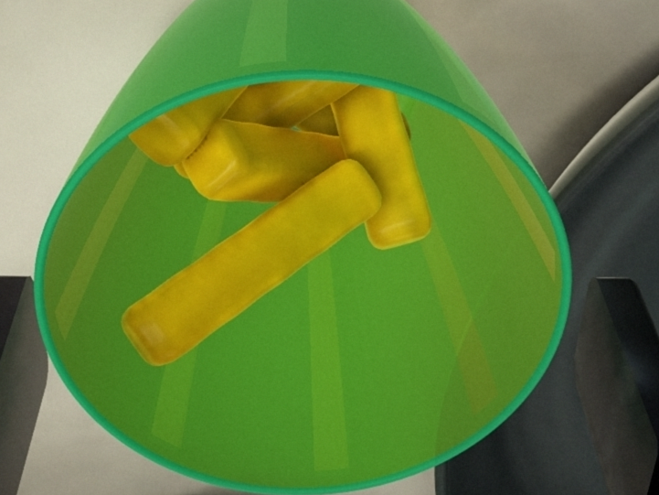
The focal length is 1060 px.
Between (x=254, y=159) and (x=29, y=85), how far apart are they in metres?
0.070

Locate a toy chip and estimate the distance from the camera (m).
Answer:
(318, 209), 0.181 m

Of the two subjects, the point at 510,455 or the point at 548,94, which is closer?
the point at 548,94

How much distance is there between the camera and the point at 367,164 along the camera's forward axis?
19.2 centimetres

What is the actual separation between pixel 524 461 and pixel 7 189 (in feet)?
0.483

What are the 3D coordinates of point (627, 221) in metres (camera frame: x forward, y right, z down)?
(0.235, 0.066, -0.006)

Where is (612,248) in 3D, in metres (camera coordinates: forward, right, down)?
(0.240, 0.064, 0.000)

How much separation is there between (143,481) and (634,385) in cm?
17.9

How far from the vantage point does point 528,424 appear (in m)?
0.271

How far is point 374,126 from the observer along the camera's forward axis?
0.193 m

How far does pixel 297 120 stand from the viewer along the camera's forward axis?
195 millimetres

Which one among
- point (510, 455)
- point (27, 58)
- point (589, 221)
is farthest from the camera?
point (510, 455)

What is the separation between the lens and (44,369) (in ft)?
0.556

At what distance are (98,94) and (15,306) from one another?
0.078 meters

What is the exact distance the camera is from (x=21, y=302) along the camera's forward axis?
0.510 ft

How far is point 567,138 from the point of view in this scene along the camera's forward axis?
9.06 inches

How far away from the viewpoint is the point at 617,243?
239 mm
